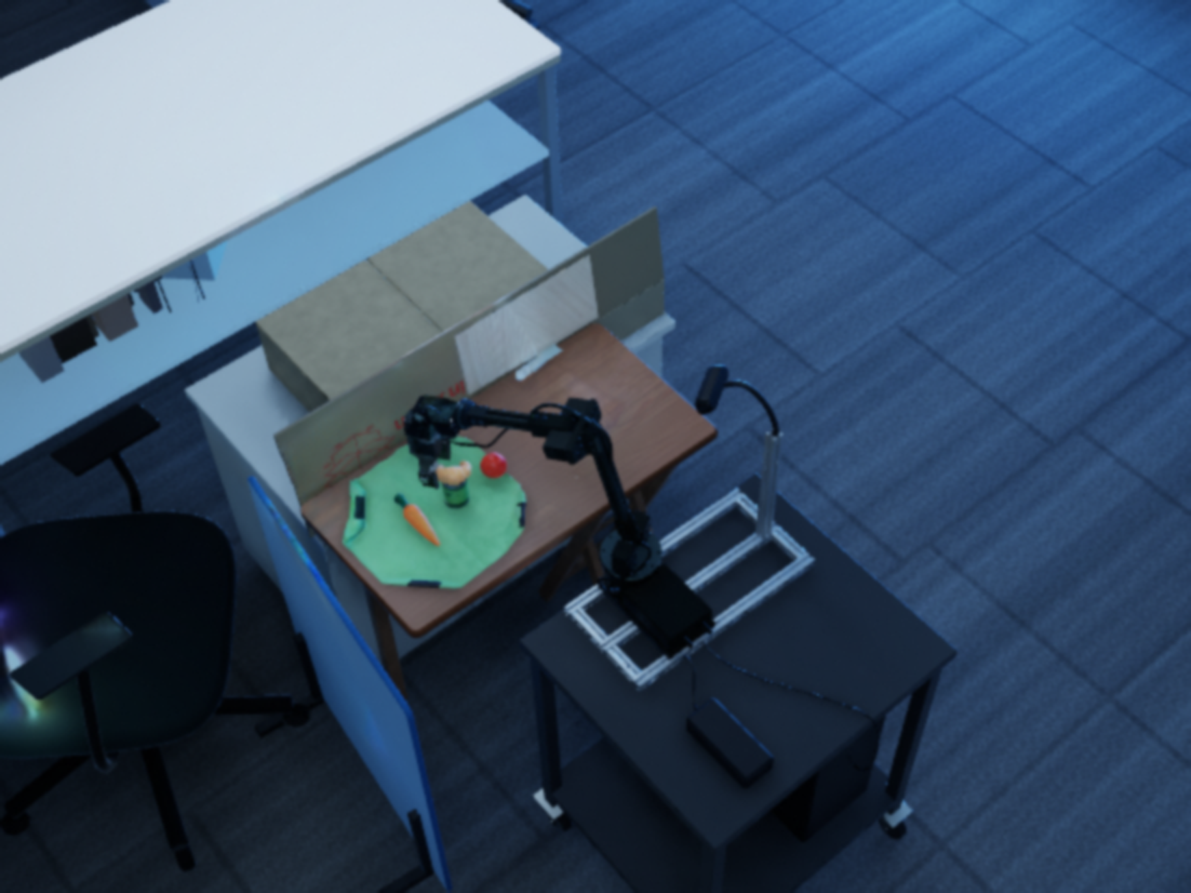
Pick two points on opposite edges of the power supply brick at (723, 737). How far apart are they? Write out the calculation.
Actual size ≈ 14.1 cm
Edges: (697, 710), (761, 777)
Apparent size = √((761 − 697)² + (777 − 710)²) = 93 px
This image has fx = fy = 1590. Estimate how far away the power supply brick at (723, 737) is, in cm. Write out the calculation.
Distance = focal length × actual size / apparent size = 1590 × 14.1 / 93 = 241.1 cm
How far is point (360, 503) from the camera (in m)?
2.713
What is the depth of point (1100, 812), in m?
3.094
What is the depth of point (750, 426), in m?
3.705
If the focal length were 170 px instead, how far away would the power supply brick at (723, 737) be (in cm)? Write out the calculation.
Distance = focal length × actual size / apparent size = 170 × 14.1 / 93 = 25.8 cm
